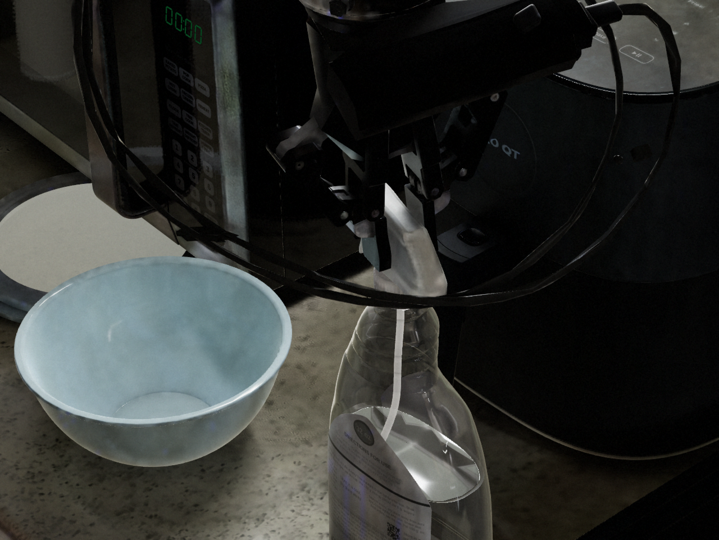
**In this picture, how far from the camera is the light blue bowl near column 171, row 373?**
162 cm

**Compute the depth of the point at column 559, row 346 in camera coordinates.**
150 cm

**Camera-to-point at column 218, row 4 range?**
154 cm

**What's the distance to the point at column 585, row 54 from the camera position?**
142 cm

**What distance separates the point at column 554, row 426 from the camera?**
154 cm

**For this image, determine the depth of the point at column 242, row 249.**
165 cm

